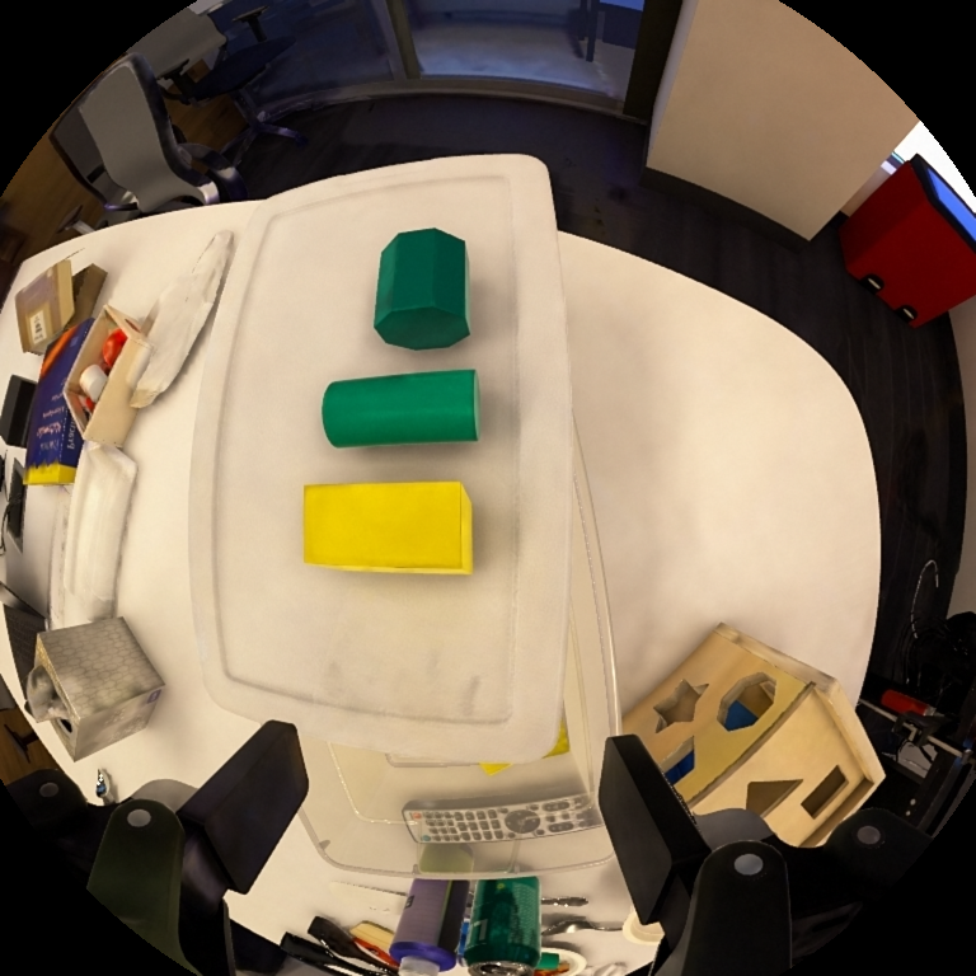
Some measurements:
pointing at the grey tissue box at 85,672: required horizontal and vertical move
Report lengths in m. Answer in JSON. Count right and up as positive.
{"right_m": -0.401, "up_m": -0.120}
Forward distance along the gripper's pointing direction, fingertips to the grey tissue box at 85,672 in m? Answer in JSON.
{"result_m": 0.143}
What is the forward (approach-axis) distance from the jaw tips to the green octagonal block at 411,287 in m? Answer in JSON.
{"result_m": 0.051}
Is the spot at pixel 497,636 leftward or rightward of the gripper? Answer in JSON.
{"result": "right"}
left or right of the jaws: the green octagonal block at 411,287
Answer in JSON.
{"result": "left"}
